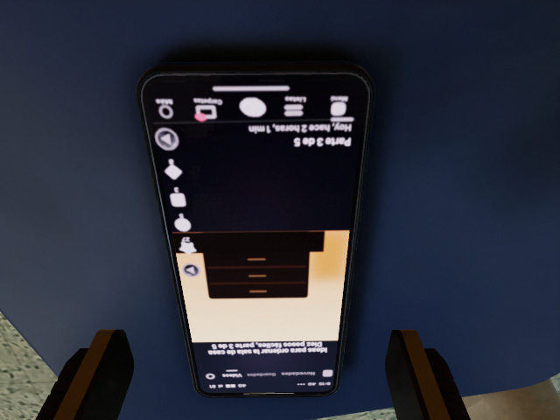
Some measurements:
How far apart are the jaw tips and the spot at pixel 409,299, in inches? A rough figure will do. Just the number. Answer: 3
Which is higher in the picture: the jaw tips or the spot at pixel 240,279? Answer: The spot at pixel 240,279
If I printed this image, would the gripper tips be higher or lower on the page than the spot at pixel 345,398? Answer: Higher
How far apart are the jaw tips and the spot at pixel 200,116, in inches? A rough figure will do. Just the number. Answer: 3
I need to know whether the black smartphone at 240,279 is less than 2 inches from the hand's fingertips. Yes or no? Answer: Yes
